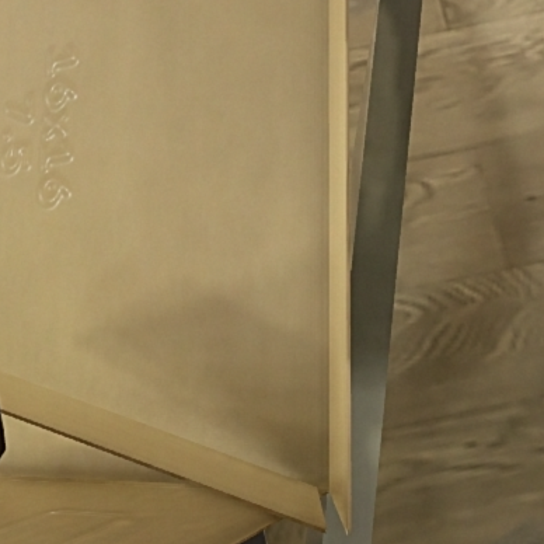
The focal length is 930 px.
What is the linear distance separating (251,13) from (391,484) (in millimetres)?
943

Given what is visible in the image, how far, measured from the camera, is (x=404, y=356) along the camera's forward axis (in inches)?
43.42

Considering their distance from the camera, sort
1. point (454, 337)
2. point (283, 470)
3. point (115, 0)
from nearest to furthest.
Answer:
point (283, 470)
point (115, 0)
point (454, 337)

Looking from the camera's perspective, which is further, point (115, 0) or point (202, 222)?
point (115, 0)

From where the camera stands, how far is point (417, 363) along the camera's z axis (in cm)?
110.1

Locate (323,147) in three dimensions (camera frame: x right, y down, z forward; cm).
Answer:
(1.0, -2.5, 18.5)

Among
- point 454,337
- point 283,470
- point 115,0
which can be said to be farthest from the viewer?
point 454,337

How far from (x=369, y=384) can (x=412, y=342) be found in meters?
0.799

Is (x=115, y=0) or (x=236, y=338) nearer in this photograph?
(x=236, y=338)

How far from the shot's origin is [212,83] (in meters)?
0.201

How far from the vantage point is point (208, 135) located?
0.199m

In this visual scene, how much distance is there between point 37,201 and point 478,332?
93.7cm

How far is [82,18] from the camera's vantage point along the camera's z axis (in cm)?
22.3

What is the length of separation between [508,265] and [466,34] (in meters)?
0.302

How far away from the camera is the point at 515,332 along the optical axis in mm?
1102

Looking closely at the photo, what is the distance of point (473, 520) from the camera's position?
42.14 inches

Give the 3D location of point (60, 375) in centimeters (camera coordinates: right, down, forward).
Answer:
(-4.7, 2.3, 20.9)

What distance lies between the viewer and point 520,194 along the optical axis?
1.128m

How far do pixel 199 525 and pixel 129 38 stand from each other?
0.115 metres

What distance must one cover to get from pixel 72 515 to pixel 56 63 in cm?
11.0

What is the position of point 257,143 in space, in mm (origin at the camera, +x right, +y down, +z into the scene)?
(-3, -27, 193)

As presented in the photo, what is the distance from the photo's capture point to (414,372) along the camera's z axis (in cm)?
110.0
